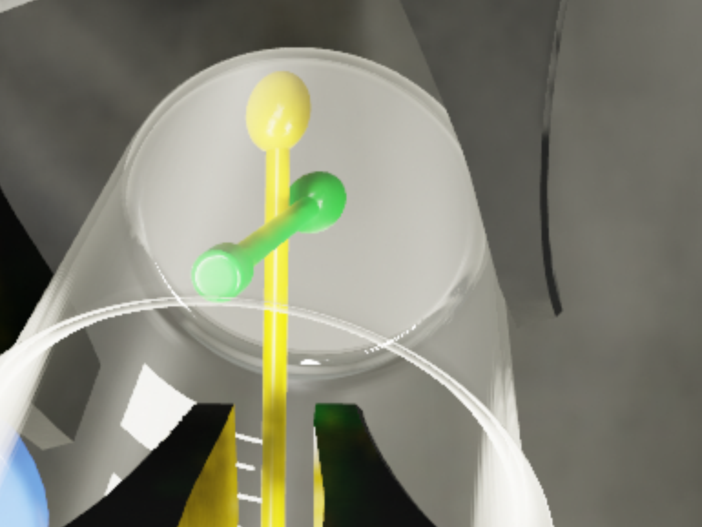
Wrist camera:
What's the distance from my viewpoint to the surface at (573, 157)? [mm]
It's 207 millimeters away.

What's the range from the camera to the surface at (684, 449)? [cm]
The surface at (684, 449) sits about 23.9 centimeters away.

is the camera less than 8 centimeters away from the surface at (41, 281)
No.

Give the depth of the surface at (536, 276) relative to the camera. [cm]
Around 15.5 centimeters.

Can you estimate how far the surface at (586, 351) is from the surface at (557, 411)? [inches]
About 0.7 inches.

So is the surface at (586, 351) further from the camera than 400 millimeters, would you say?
No.

